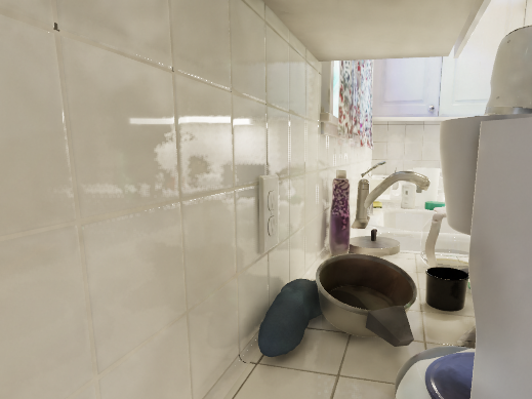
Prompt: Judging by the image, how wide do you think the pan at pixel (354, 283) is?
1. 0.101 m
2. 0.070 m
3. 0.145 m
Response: 3. 0.145 m

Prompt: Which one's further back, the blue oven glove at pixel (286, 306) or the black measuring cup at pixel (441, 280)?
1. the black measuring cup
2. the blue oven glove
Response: 1. the black measuring cup

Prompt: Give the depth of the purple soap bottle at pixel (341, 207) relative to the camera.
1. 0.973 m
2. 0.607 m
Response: 1. 0.973 m

